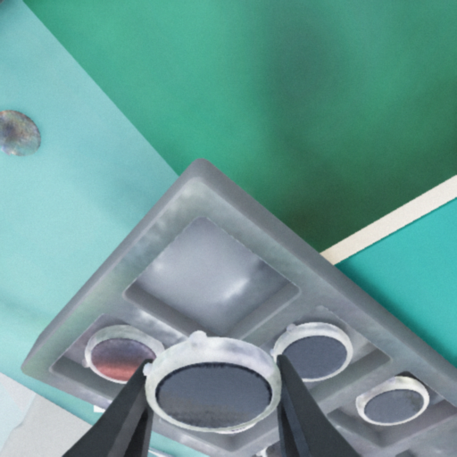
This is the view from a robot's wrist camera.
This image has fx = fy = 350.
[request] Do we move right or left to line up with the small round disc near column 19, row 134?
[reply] left
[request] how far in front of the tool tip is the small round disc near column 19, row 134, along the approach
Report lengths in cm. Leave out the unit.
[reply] 20.1
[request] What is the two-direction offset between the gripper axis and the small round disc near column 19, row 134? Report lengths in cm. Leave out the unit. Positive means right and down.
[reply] -16.7, -3.1
